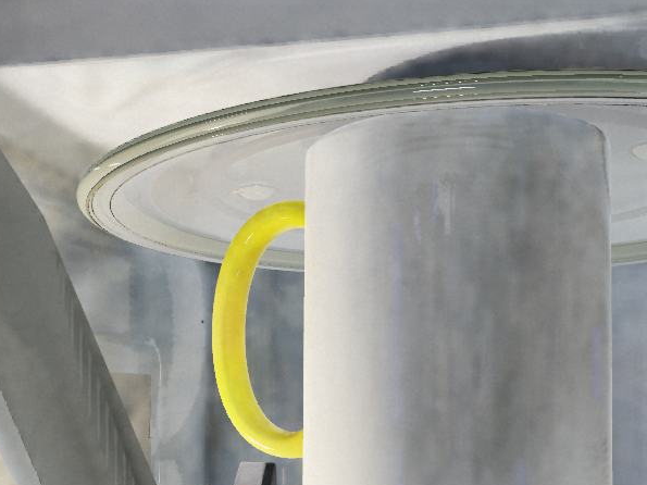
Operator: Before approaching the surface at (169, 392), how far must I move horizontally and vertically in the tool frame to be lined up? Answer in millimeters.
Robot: 116 left, 63 down
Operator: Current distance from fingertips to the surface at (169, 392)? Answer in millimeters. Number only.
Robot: 254
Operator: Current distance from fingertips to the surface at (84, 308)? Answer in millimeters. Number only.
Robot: 193
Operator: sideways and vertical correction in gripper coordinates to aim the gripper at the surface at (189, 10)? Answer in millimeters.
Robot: 67 left, 92 up
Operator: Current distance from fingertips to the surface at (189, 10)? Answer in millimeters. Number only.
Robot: 122
